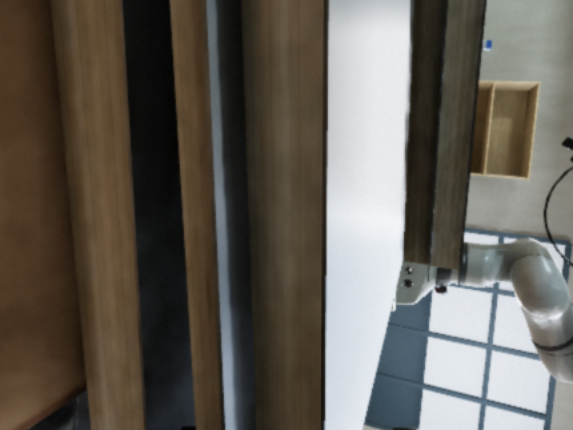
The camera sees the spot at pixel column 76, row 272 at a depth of 11cm.
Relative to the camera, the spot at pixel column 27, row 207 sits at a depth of 9cm.
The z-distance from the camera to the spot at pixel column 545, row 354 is 97cm.
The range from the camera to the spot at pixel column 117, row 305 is 10cm.
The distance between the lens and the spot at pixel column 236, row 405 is 9cm.
